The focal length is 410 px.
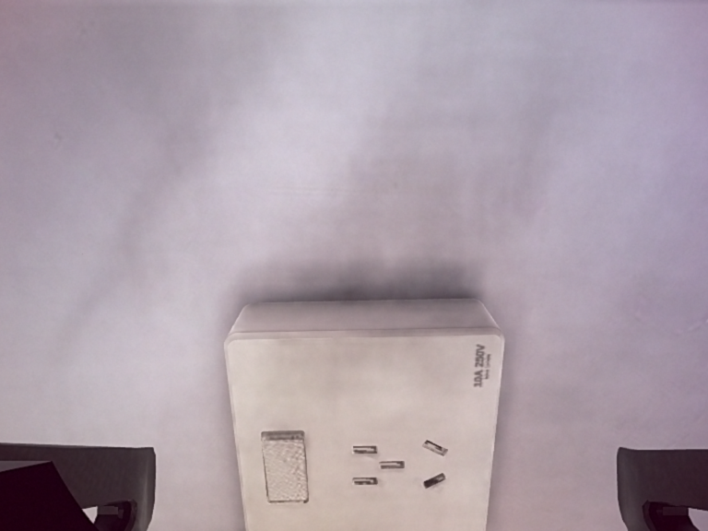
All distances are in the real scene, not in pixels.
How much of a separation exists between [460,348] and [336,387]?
0.133 feet

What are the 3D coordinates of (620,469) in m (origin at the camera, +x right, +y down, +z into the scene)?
(0.055, 0.043, 0.085)

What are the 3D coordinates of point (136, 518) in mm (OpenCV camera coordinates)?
(-40, 48, 77)

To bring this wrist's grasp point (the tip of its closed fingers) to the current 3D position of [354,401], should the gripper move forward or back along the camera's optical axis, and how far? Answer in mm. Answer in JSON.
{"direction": "forward", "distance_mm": 45}

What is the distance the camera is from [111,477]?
0.231ft

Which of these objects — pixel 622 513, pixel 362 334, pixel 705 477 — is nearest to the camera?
pixel 705 477

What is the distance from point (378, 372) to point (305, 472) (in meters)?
0.044

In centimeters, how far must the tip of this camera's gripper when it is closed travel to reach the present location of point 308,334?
5.0

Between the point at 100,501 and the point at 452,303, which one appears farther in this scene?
the point at 452,303

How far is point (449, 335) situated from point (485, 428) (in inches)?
1.43

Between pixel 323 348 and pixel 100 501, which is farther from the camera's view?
pixel 323 348

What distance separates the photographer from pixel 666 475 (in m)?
0.071

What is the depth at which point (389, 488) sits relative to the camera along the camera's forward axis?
14.1cm

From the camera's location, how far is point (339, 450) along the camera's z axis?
0.136 meters

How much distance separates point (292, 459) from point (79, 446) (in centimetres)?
8.4

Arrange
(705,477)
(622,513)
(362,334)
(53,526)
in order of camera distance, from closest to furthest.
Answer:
(53,526) < (705,477) < (622,513) < (362,334)

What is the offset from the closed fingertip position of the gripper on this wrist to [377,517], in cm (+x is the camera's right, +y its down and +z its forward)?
(0.2, 4.4, 5.9)

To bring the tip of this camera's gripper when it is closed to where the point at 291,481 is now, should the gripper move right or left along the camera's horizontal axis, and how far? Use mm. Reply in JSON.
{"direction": "left", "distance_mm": 27}

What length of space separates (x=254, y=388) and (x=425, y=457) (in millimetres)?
61

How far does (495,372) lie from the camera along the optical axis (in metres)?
0.129

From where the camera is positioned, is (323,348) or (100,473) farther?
(323,348)

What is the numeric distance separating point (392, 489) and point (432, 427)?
0.028 m

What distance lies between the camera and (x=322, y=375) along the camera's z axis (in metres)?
0.128

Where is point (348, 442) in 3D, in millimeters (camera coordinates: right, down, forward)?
(-1, 59, 135)

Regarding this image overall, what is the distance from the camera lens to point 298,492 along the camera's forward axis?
14.1cm

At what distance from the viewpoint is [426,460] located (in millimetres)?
138

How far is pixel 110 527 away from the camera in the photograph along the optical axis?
0.075 metres
